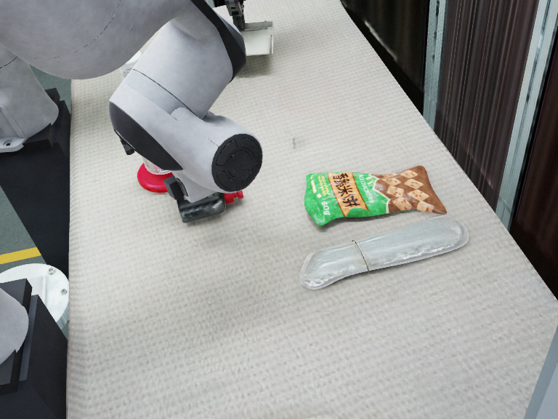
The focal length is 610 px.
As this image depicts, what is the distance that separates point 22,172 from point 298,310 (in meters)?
0.663

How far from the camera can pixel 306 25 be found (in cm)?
133.9

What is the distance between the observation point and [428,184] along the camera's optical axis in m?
0.944

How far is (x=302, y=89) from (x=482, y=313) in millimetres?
572

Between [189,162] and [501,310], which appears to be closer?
[189,162]

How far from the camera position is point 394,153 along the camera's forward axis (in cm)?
101.1

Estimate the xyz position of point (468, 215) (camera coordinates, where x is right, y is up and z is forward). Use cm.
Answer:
(27.9, -0.9, 89.8)

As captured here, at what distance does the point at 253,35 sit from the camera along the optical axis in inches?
48.72

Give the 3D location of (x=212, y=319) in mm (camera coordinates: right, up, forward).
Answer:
(-89, -147, 818)

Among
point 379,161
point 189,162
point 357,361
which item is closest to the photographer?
point 189,162

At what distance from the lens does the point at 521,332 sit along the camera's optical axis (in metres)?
0.754

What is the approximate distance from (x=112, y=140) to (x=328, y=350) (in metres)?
0.593

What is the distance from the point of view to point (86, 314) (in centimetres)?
84.7

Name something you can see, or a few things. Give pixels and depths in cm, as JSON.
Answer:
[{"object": "rectangular slab", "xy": [254, 46], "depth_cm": 120.5}]

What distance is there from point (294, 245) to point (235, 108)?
1.211 ft

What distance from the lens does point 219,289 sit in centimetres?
85.3

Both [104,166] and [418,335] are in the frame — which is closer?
[418,335]

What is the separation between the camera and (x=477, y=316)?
2.549ft
